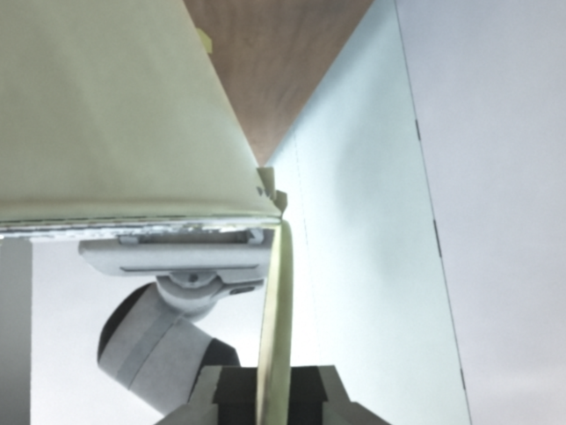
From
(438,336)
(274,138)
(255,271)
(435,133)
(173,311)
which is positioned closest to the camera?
(435,133)

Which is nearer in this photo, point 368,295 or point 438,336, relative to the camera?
point 438,336

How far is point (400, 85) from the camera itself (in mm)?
288

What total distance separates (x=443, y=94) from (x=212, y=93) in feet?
0.766

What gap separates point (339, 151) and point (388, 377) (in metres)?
0.306

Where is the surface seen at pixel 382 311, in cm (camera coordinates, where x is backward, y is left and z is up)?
(-36.5, -12.3, -12.1)

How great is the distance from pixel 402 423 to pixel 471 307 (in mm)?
202

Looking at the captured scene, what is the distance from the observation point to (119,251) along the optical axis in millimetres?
256

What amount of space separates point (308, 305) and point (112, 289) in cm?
62.4

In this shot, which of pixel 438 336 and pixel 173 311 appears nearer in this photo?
pixel 438 336

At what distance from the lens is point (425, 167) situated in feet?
0.877

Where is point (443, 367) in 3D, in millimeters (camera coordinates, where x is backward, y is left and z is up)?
(-275, -147, -141)

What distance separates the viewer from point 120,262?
276mm

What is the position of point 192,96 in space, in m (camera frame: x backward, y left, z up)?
(-0.068, 0.022, 0.028)

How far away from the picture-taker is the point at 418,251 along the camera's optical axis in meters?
0.289

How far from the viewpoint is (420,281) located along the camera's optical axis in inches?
11.49

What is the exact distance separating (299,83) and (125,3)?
0.919 ft

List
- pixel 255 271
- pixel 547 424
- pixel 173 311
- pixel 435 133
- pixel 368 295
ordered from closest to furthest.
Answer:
pixel 547 424, pixel 435 133, pixel 255 271, pixel 173 311, pixel 368 295

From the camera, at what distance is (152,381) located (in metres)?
0.325

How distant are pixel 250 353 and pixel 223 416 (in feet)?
3.249

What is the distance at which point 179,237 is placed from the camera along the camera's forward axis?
284mm

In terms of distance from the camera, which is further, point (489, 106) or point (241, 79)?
point (241, 79)

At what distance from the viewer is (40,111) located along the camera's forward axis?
4.8cm
